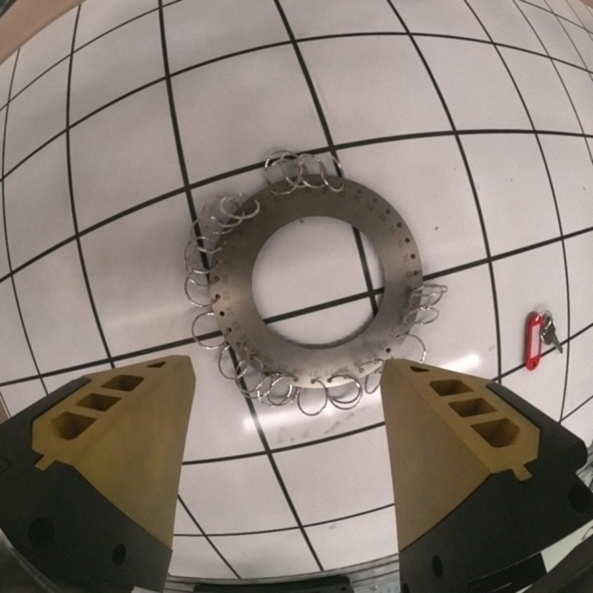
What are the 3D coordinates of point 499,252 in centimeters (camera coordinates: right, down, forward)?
(15.6, -3.4, 18.7)

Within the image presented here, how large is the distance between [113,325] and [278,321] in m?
0.12

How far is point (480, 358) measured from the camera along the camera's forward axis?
0.20 meters

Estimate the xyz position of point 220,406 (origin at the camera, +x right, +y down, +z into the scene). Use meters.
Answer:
(-0.055, 0.080, 0.197)

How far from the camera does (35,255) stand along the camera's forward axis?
180 mm

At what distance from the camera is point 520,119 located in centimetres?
17.2

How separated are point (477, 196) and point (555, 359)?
179mm

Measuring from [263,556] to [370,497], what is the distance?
140mm

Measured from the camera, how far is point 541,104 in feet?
0.56

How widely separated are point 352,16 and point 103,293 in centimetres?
29.8

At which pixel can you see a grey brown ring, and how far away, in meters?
[390,310], 0.186 meters

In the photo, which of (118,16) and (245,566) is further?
(245,566)

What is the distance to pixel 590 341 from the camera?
0.20 m

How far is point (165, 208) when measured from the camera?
0.588 feet

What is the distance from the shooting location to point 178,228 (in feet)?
0.59

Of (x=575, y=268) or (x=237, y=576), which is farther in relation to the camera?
(x=237, y=576)

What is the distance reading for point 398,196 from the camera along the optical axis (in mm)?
181

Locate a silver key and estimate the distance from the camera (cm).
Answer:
[533,326], 19.0 cm
